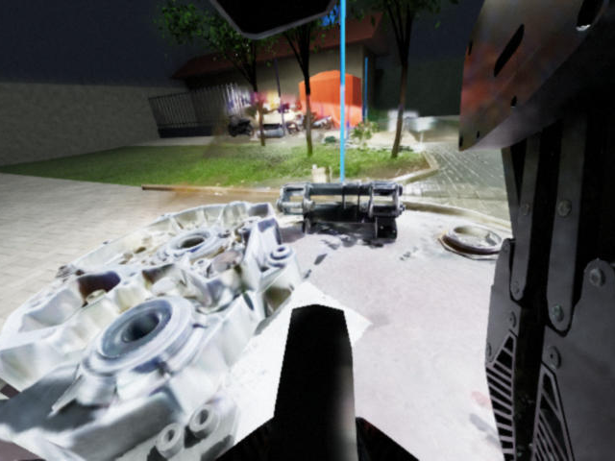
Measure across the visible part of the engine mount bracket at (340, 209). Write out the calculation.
Real size: about 18.2 cm
Edges: (276, 209), (405, 209)
Size in pixels = 405 - 276 = 129 px
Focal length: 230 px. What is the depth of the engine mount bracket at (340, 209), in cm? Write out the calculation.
Distance = focal length * real size / size in pixels = 230 * 18.2 / 129 = 32.4 cm
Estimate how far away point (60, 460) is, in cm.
11.6
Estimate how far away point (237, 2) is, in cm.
10.3
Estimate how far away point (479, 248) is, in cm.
28.0
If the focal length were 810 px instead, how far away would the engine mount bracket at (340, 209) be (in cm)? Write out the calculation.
Distance = focal length * real size / size in pixels = 810 * 18.2 / 129 = 114.3 cm
